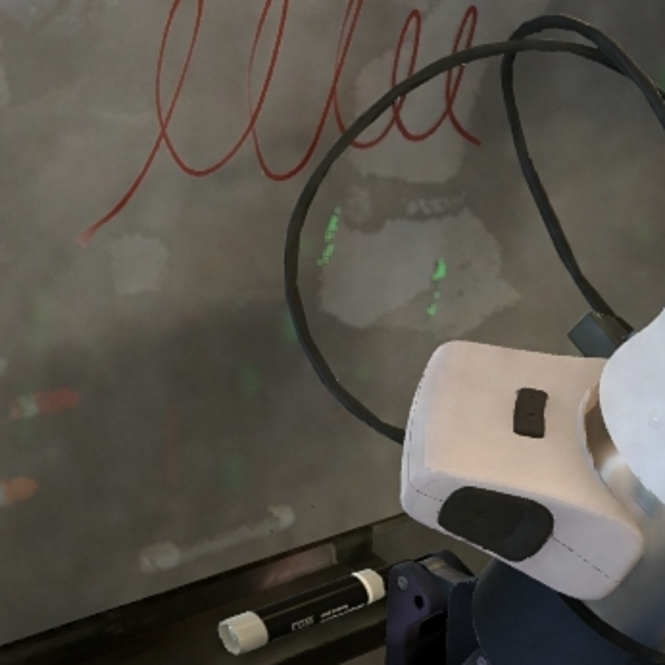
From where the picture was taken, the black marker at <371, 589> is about 26.8 inches away.
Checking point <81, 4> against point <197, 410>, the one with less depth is point <81, 4>.
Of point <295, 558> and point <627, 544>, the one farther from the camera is point <295, 558>.
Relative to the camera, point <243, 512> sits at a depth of 26.2 inches.
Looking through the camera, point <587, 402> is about 14.7 inches away.
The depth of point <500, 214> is 27.8 inches.
